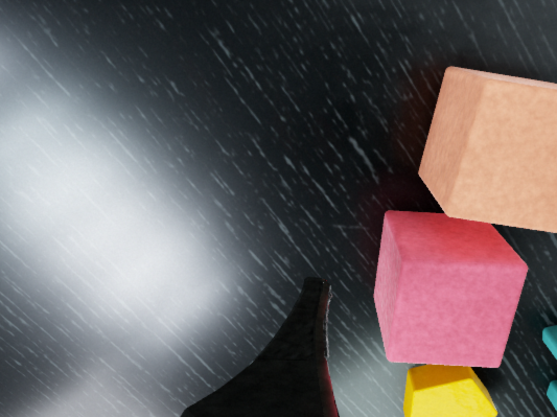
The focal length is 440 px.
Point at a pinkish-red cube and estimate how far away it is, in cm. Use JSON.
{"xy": [434, 302], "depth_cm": 12.3}
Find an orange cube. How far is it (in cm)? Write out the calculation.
Position in the image: (554, 161)
Edge pixels: (502, 224), (537, 80)
Size in the image = √((537 − 502)² + (224 − 80)²) = 148 px
Physical size ≈ 3.6 cm
Distance = focal length × physical size / size in the image = 440 × 3.6 / 148 = 10.7 cm
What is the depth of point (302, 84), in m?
0.13
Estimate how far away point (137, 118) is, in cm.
13.9
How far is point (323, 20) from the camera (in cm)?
12.7
